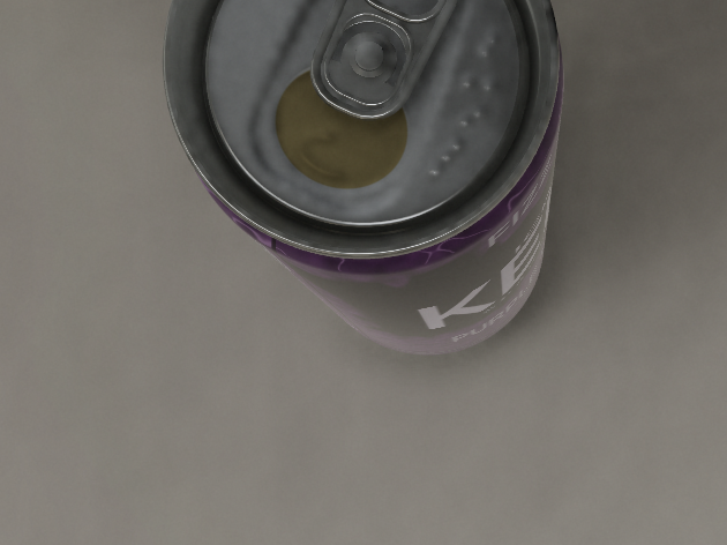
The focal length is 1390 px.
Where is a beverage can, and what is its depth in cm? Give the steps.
Position in the image: (360, 29)
Endpoints: (162, 78), (559, 129)
Span in pixels = √((559 − 162)² + (129 − 78)²) = 400 px
True span ≈ 5.5 cm
Depth = focal length × true span ÷ span in pixels = 1390 × 5.5 ÷ 400 = 19.1 cm
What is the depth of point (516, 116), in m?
0.195
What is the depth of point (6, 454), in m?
0.343
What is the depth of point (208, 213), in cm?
34.4
